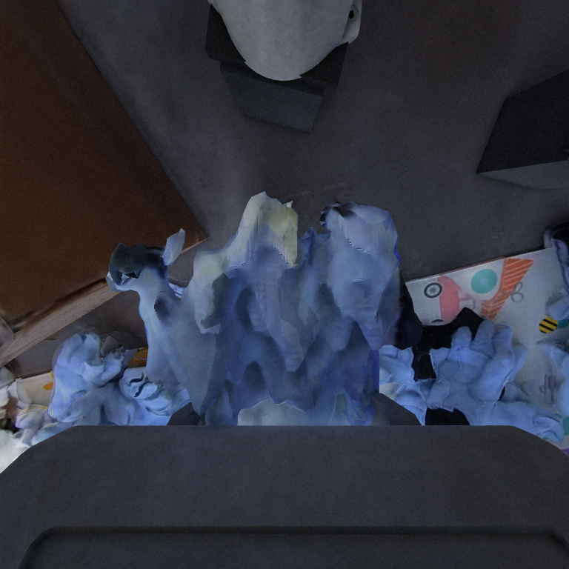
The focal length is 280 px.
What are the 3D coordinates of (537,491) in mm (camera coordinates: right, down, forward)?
(80, 65, 87)

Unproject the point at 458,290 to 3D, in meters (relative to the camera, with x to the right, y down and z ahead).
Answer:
(0.408, 0.013, 0.645)

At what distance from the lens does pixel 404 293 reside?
0.418 feet

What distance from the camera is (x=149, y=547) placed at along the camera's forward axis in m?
0.075

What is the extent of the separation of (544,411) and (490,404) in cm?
14.4

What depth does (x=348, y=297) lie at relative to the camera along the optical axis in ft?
0.389

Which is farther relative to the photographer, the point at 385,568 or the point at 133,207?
the point at 133,207

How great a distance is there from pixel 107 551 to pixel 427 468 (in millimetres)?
99

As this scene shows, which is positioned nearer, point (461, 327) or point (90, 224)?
point (90, 224)

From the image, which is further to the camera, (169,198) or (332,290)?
(169,198)

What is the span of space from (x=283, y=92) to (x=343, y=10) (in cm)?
12.3

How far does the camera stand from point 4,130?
245 millimetres

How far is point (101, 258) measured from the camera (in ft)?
0.906

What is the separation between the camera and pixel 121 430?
11.0 cm

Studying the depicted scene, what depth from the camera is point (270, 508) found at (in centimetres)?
8.2

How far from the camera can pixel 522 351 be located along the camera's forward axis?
622 mm

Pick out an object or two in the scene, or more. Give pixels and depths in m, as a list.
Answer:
- light blue glove (313, 349): 0.129 m

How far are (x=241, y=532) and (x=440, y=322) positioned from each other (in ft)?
2.329
